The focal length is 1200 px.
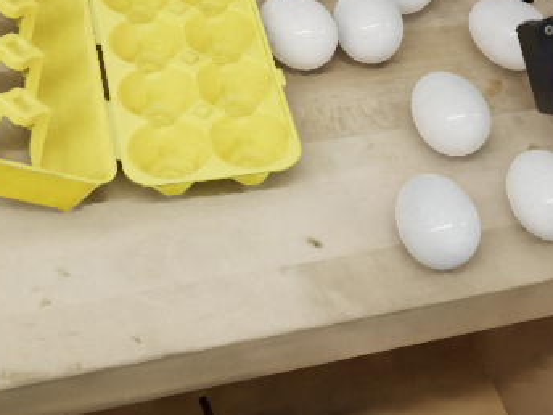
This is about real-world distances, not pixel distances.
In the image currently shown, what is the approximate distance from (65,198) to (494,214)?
25.3 centimetres

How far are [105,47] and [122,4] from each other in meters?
0.069

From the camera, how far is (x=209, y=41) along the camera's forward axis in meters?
0.788

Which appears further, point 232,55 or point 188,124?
point 232,55

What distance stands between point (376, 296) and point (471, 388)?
1.213 feet

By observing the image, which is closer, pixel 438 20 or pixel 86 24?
pixel 86 24

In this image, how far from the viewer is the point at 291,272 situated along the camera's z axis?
679 millimetres

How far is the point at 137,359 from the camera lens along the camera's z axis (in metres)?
0.631

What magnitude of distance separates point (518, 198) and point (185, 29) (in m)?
0.238

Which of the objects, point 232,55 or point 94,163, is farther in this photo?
point 232,55

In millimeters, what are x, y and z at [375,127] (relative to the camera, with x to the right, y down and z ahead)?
(63, -51, 764)

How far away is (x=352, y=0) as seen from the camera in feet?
2.571

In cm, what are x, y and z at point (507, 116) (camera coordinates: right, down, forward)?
(15.2, -6.0, 78.3)

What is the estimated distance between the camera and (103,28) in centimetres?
75.9

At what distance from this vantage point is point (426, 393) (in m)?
1.004

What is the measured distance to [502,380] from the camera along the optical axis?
100.6cm

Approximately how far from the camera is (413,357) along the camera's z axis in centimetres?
102.7

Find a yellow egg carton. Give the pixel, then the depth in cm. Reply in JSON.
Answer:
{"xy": [166, 71], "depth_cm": 74.4}
